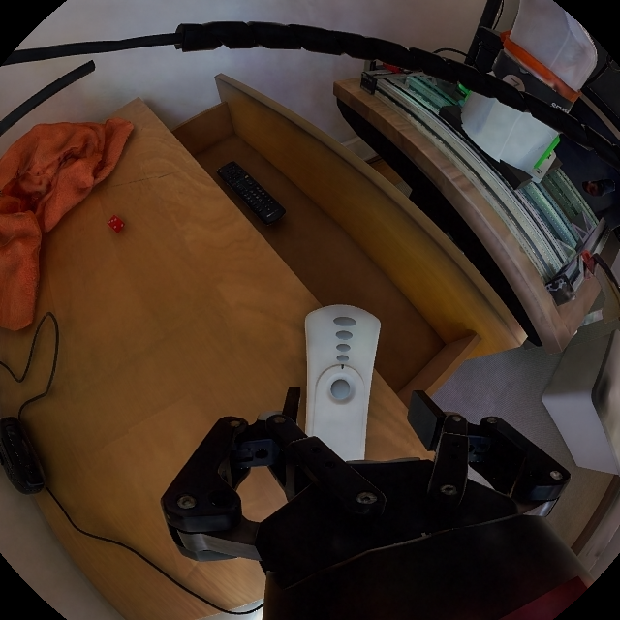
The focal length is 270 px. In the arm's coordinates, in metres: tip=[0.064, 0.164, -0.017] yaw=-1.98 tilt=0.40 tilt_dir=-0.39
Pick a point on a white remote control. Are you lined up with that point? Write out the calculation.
White remote control: pixel (343, 363)
Spot straight below the gripper: (348, 398)
Error right in the picture ≈ -0.004 m
Error up in the picture ≈ 0.025 m
Picture right, in the arm's axes = (cos(yaw), sin(yaw)) = (cos(-1.98), sin(-1.98)) = (-0.398, -0.917)
Picture up, in the arm's axes = (-sin(yaw), cos(yaw)) = (0.917, -0.398)
Move = error right × picture right + error up × picture up = -0.004 × (-0.398, -0.917) + 0.025 × (0.917, -0.398) = (0.025, -0.006) m
Goal = tip + move = (0.064, 0.164) + (0.025, -0.006) = (0.089, 0.158) m
Length of the move = √(0.025² + (-0.006)²) = 0.026 m
Lined up (within 0.02 m)? 0.026 ≥ 0.02, so no
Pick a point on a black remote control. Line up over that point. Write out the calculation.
Black remote control: pixel (262, 208)
Spot straight below the gripper: (348, 398)
Error right in the picture ≈ -0.136 m
Error up in the picture ≈ 0.326 m
Picture right, in the arm's axes = (cos(yaw), sin(yaw)) = (cos(-1.98), sin(-1.98)) = (-0.398, -0.917)
Picture up, in the arm's axes = (-sin(yaw), cos(yaw)) = (0.917, -0.398)
Move = error right × picture right + error up × picture up = -0.136 × (-0.398, -0.917) + 0.326 × (0.917, -0.398) = (0.353, -0.005) m
Goal = tip + move = (0.064, 0.164) + (0.353, -0.005) = (0.417, 0.159) m
Length of the move = √(0.353² + (-0.005)²) = 0.353 m
Lined up to begin with (within 0.02 m)? 0.353 ≥ 0.02, so no
